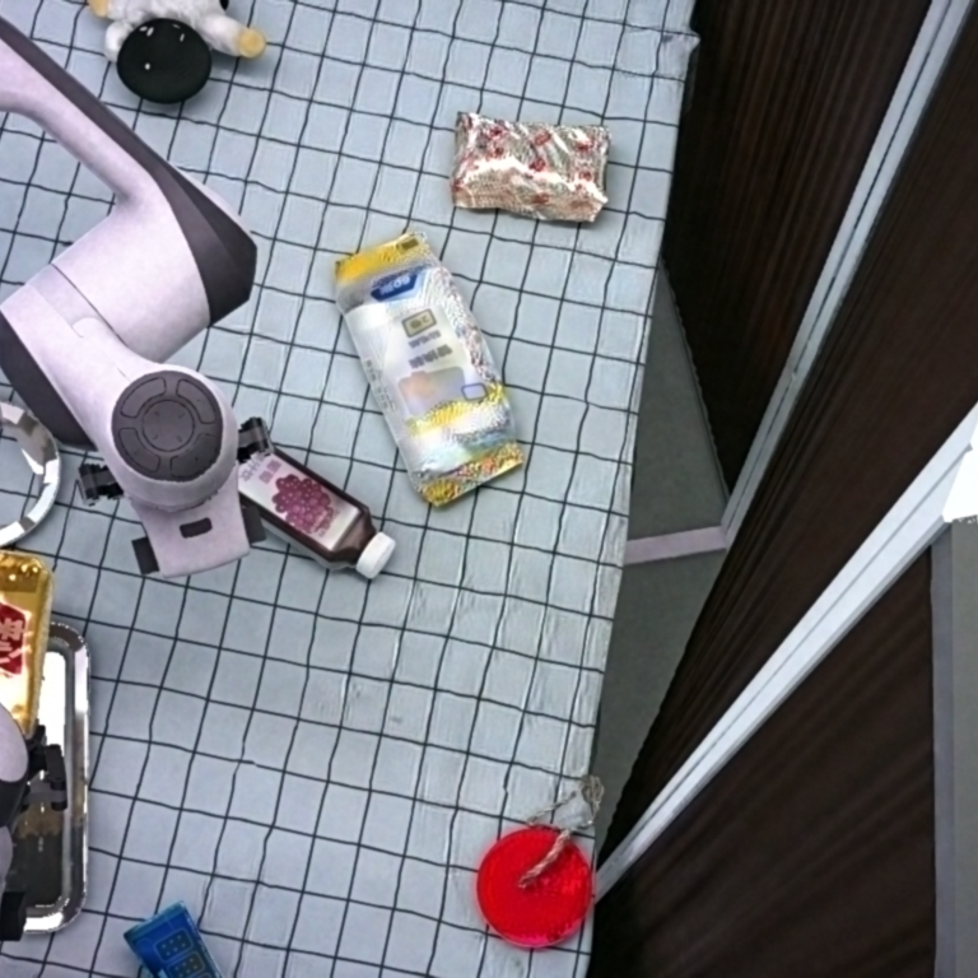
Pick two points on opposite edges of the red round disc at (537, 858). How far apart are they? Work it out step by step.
Real size ≈ 8.1 cm
Endpoints: (487, 853), (588, 864)
Size in the image = √((588 - 487)² + (864 - 853)²) = 102 px
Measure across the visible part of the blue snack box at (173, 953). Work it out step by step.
Real size ≈ 5.0 cm
Endpoints: (143, 969), (202, 938)
Size in the image = √((202 - 143)² + (969 - 938)²) = 67 px
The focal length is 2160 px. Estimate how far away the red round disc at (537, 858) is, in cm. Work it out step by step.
Distance from the camera = focal length × real size / size in the image = 2160 × 8.1 / 102 = 171.5 cm
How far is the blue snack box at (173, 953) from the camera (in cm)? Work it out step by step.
Distance from the camera = focal length × real size / size in the image = 2160 × 5.0 / 67 = 161.2 cm
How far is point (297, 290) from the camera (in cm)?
187.8
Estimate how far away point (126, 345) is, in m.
1.380
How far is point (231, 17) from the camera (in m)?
1.953
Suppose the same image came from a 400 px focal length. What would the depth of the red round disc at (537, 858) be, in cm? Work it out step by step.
Distance from the camera = focal length × real size / size in the image = 400 × 8.1 / 102 = 31.8 cm
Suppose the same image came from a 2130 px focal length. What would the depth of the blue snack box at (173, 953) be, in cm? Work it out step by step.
Distance from the camera = focal length × real size / size in the image = 2130 × 5.0 / 67 = 159.0 cm
